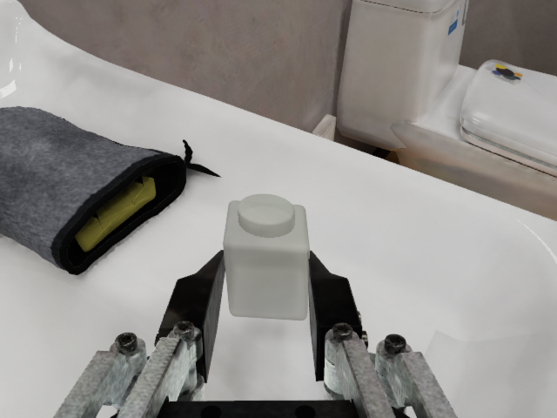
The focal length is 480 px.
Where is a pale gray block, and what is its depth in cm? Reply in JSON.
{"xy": [251, 241], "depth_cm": 17.4}
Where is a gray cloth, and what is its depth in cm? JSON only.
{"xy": [83, 171], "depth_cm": 26.9}
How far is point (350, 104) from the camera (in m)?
1.070
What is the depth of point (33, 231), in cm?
25.0
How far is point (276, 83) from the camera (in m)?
0.858
